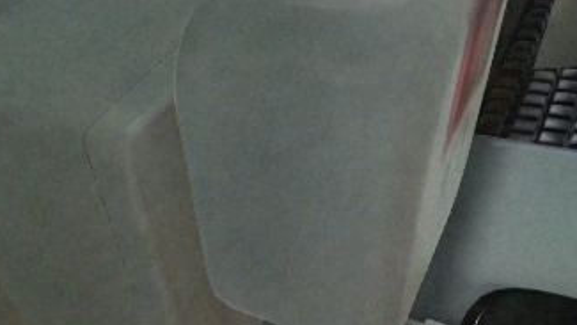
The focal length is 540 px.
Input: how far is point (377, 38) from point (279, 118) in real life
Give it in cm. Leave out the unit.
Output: 1.5
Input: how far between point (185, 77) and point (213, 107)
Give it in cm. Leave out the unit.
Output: 0.6
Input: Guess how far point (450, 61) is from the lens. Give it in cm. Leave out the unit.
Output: 7.2
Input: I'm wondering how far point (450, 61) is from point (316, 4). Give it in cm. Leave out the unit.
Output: 1.8
